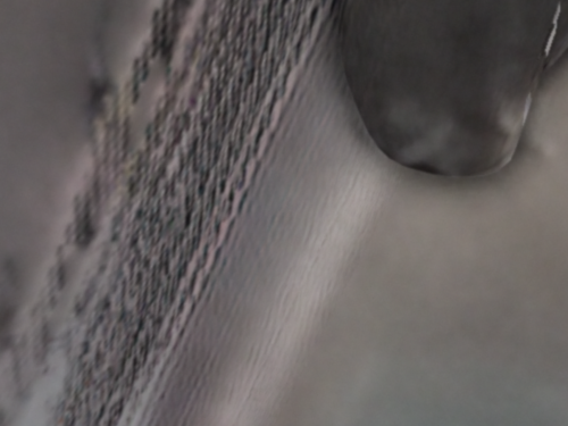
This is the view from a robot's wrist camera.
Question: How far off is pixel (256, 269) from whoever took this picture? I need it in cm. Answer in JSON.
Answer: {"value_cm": 10.8}

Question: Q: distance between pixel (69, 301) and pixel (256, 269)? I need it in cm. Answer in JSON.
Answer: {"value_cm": 3.2}

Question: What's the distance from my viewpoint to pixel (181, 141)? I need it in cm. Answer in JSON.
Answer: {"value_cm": 9.2}

